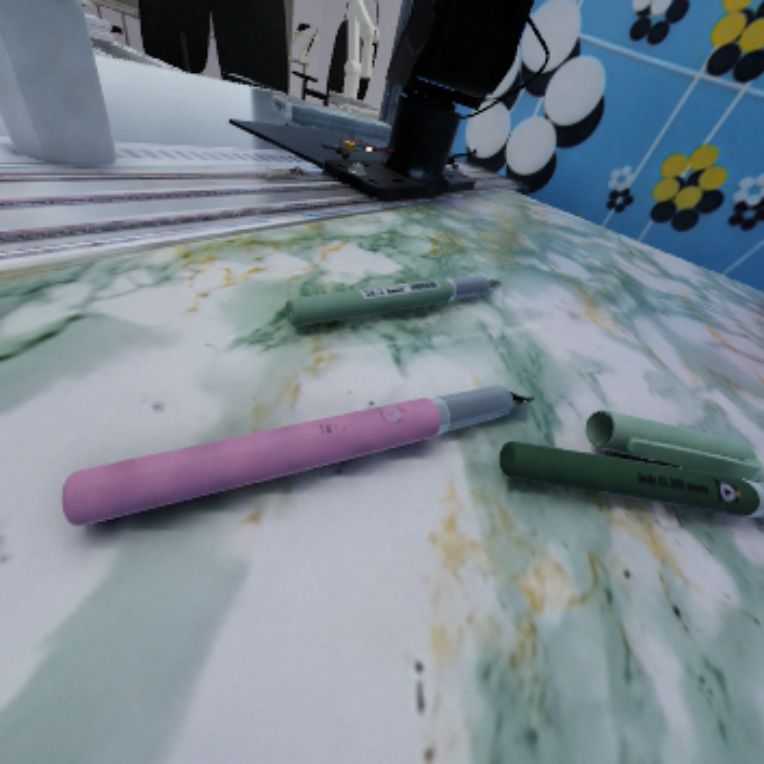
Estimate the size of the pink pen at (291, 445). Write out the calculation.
Real size ≈ 10.6 cm
Edges: (63, 502), (508, 391)
Apparent size = √((508 − 63)² + (502 − 391)²) = 459 px
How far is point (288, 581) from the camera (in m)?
0.06
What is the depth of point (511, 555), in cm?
7.9
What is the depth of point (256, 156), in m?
0.28
